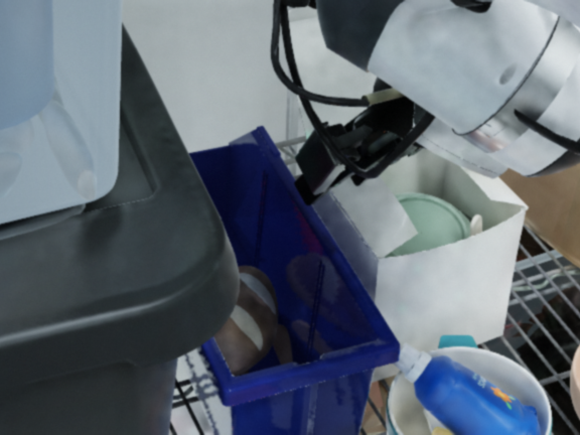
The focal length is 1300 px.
How far is pixel 423,241 beyond pixel 467,98 as seen from the camera? Answer in a sentence. The depth of pixel 423,241 exceeds that of pixel 467,98 by 377 mm.
Depth of pixel 347,404 minus depth of pixel 365,18? Answer in a sentence. With pixel 365,18 set to zero depth, pixel 347,404 sits at 299 mm.
which is nearer, pixel 455,398 or pixel 135,433
Answer in a sentence. Looking at pixel 455,398 and pixel 135,433, what sits nearer the lens is pixel 135,433.
the depth at pixel 290,14? Answer in a sentence. The distance between the lens and pixel 290,14 is 1068 mm.
Between pixel 455,398 and pixel 365,18, how far is it? Answer in a sentence. Pixel 365,18 and pixel 455,398 sit about 398 mm from each other.
I'm wondering how far pixel 290,14 is from pixel 135,433. Answer in a sentence. Taking depth into account, pixel 135,433 and pixel 290,14 are 394 mm apart.
